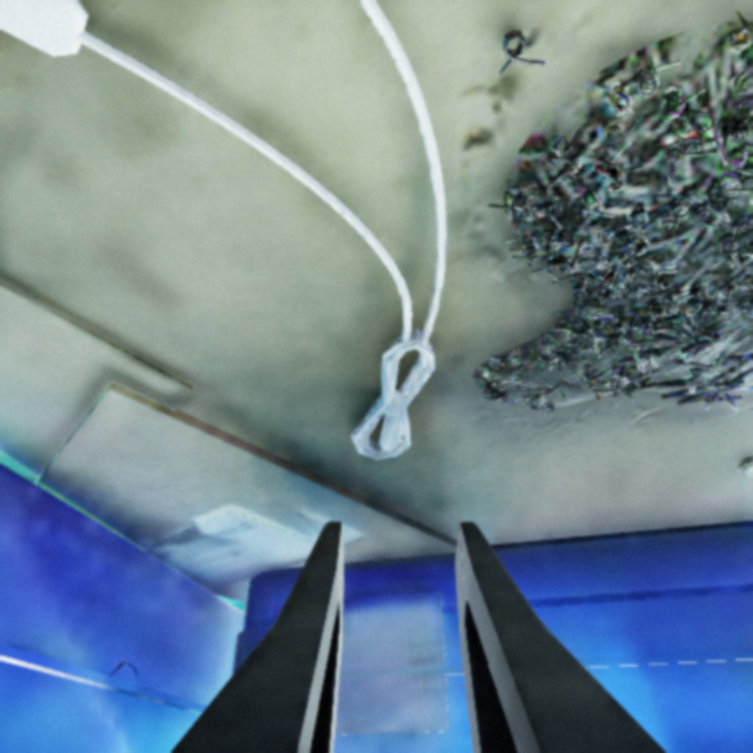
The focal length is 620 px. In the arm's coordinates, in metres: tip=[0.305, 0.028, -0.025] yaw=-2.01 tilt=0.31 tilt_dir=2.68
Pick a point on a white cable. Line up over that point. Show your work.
White cable: pixel (68, 19)
Where the gripper would land: (397, 409)
Error right in the image ≈ -0.045 m
Error up in the image ≈ 0.088 m
Image right, in the arm's axes = (cos(yaw), sin(yaw)) = (cos(-2.01), sin(-2.01)) = (-0.425, -0.905)
Image up, in the arm's axes = (-sin(yaw), cos(yaw)) = (0.905, -0.425)
Move = error right * image right + error up * image up = -0.045 * (-0.425, -0.905) + 0.088 * (0.905, -0.425) = (0.099, 0.003) m
New position = tip + move = (0.305, 0.028) + (0.099, 0.003) = (0.404, 0.031) m
Length of the move = sqrt(0.099^2 + 0.003^2) = 0.099 m
Lined up to begin with (within 0.02 m)? 0.099 >= 0.02, so no
